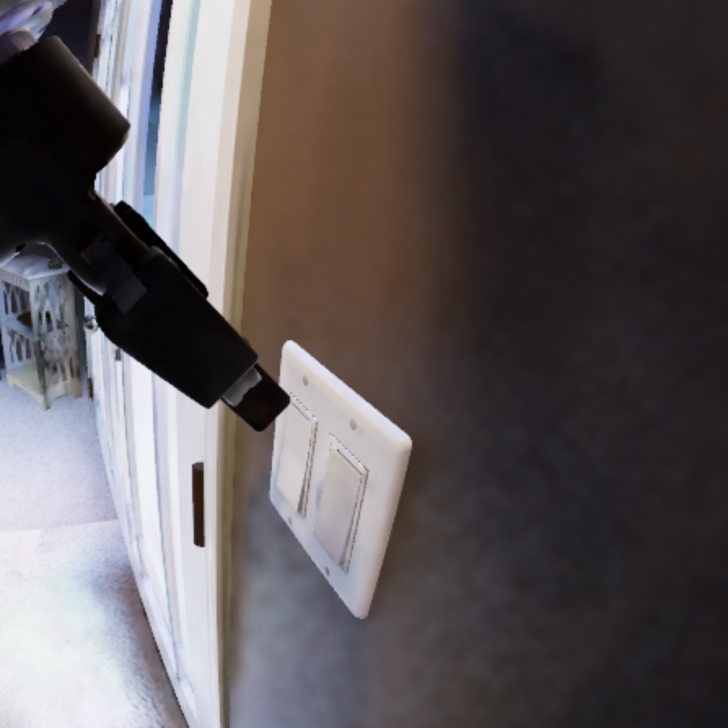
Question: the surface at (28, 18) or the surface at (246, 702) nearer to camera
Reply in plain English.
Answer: The surface at (28, 18) and the surface at (246, 702) differ in depth, and the closer of them is the surface at (28, 18).

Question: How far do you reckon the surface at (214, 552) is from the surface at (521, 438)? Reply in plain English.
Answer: distance from the surface at (214, 552) to the surface at (521, 438) is roughly 357 mm

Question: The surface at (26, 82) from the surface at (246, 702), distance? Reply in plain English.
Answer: The surface at (26, 82) and the surface at (246, 702) sit about 593 mm from each other.

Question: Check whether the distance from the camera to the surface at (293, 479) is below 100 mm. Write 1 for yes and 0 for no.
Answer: 0

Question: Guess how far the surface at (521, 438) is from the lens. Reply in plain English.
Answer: From the lens, the surface at (521, 438) is about 153 mm away.

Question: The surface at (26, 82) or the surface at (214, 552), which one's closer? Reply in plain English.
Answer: Of the surface at (214, 552) and the surface at (26, 82), the lower depth value goes to the surface at (26, 82).

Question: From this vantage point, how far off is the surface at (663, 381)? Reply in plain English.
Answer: From the viewpoint of this photo, the surface at (663, 381) is 112 mm away.

